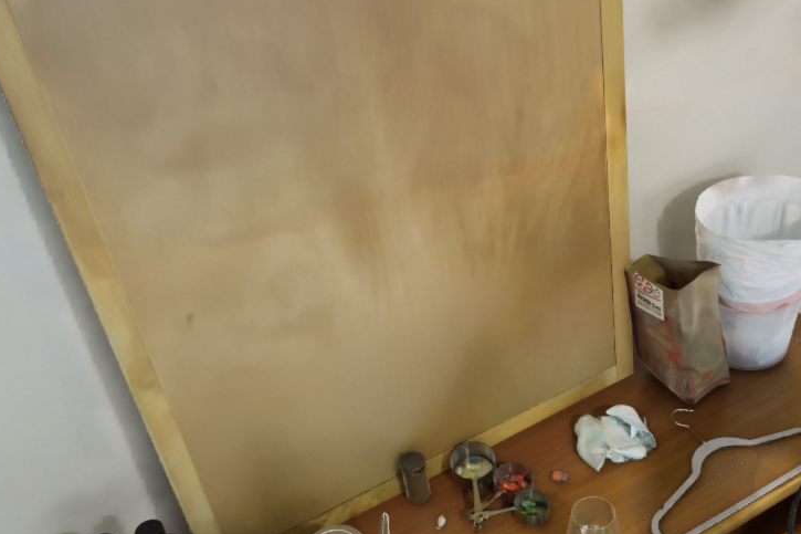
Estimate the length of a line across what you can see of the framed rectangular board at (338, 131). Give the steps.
True size ~ 89.9 cm
Edge pixels: (68, 248), (623, 9)
Size in the image = sqrt((623 - 68)**2 + (248 - 9)**2) = 604 px
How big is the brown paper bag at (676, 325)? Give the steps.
True size ~ 27.2 cm
Edge pixels: (672, 258), (682, 399)
Size in the image = sqrt((682 - 672)**2 + (399 - 258)**2) = 141 px
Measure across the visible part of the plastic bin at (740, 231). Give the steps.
True size ~ 37.1 cm
Edge pixels: (765, 174), (765, 367)
Size in the image = 367 - 174 = 193 px
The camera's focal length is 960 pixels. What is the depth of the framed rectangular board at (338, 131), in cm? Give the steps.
Distance from the camera = focal length * true size / size in the image = 960 * 89.9 / 604 = 142.9 cm
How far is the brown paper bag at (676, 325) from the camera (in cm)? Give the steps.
Distance from the camera = focal length * true size / size in the image = 960 * 27.2 / 141 = 185.2 cm
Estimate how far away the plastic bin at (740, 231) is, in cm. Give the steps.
Distance from the camera = focal length * true size / size in the image = 960 * 37.1 / 193 = 184.5 cm
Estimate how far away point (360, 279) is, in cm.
149.7
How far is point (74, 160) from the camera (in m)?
1.198
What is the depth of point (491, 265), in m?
1.617
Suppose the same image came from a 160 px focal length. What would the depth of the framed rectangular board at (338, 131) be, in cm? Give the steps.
Distance from the camera = focal length * true size / size in the image = 160 * 89.9 / 604 = 23.8 cm
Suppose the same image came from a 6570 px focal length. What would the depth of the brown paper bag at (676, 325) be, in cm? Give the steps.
Distance from the camera = focal length * true size / size in the image = 6570 * 27.2 / 141 = 1267.4 cm
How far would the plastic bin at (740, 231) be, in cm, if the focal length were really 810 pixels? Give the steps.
Distance from the camera = focal length * true size / size in the image = 810 * 37.1 / 193 = 155.7 cm
